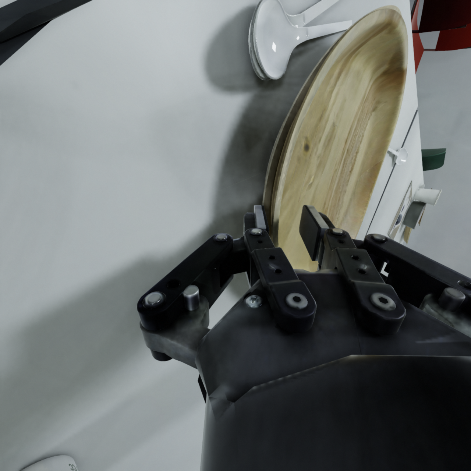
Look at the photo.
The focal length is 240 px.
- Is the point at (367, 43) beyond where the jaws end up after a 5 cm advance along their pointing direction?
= Yes
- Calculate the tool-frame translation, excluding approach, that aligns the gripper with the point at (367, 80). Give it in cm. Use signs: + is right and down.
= [+9, -9]
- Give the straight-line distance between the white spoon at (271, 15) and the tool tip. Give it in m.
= 0.12
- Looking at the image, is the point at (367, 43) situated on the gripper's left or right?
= right
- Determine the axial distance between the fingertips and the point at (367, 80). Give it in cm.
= 12
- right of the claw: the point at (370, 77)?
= Yes
